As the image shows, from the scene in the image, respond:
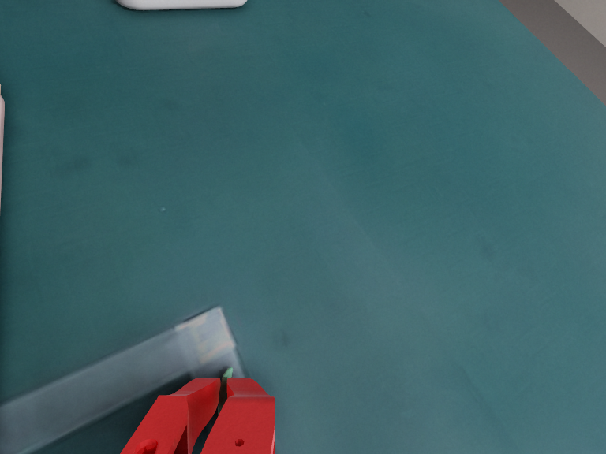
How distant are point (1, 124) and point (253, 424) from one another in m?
0.178

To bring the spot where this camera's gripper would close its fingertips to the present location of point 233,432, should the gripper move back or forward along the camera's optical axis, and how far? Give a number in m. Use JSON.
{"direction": "back", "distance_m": 0.048}

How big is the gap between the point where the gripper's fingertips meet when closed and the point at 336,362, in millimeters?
39

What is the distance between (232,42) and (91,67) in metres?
0.091

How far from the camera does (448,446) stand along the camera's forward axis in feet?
0.445

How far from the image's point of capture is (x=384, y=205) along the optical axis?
0.182m

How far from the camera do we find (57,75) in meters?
0.159

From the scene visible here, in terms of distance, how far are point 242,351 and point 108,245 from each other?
0.254 ft

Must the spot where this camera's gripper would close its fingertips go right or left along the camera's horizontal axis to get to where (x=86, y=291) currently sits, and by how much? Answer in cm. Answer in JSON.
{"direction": "left", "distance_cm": 7.3}

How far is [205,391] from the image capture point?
0.344ft

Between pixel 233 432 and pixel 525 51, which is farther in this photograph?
pixel 525 51

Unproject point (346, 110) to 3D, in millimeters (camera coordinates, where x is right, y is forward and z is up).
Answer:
(30, 207, 81)

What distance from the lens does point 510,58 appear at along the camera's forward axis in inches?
11.63

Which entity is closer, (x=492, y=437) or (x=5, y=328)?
(x=5, y=328)

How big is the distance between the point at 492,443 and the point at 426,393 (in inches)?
1.45

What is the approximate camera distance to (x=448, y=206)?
0.195 m

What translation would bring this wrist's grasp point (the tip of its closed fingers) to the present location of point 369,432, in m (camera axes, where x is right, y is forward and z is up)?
(0.047, 0.010, -0.025)

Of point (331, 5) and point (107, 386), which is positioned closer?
point (107, 386)

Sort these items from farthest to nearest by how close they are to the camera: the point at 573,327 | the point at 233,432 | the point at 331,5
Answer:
the point at 331,5
the point at 573,327
the point at 233,432

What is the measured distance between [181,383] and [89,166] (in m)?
0.113

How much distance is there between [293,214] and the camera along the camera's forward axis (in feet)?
0.533

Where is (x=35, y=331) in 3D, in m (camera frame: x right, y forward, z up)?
(-0.105, 0.111, -0.041)

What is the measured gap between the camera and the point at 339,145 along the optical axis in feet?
0.631

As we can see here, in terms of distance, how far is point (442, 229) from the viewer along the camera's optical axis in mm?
186

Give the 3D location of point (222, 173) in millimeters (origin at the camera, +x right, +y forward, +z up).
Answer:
(-45, 161, 30)

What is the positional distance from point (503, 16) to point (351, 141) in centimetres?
28.4

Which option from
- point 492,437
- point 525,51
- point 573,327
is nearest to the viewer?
point 492,437
